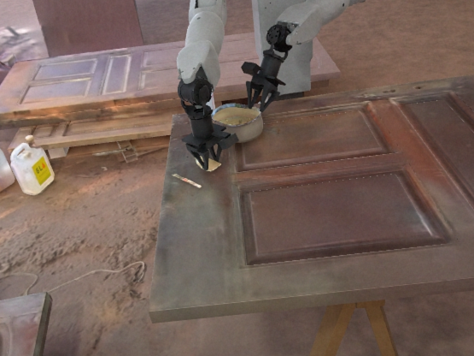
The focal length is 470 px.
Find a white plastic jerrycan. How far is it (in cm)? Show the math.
Location: (33, 181)
Opposite edges: (20, 144), (43, 189)
Apparent size = sqrt((43 - 20)^2 + (189 - 144)^2) = 51 px
Physical size ≈ 28.1 cm
Depth = focal length * physical size / apparent size = 470 * 28.1 / 51 = 259.0 cm
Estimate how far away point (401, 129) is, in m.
1.319
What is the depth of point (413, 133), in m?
1.300
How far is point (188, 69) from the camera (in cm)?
113.5
